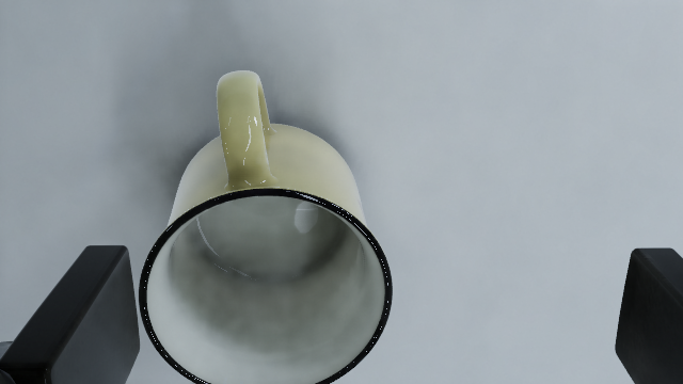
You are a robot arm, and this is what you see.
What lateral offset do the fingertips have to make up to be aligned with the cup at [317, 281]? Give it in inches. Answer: 0.7 in left
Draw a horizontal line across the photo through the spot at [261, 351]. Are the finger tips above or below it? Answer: Above
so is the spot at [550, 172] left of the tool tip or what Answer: No
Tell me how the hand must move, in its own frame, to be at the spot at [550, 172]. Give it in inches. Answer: 3.8 in right, 2.3 in down, 8.3 in forward
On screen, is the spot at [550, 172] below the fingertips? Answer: No
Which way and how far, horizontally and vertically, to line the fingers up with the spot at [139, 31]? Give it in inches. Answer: 3.7 in left, 0.6 in up
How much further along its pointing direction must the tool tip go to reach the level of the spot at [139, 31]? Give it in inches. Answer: Approx. 7.4 in
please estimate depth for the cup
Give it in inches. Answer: Approx. 13.6 in
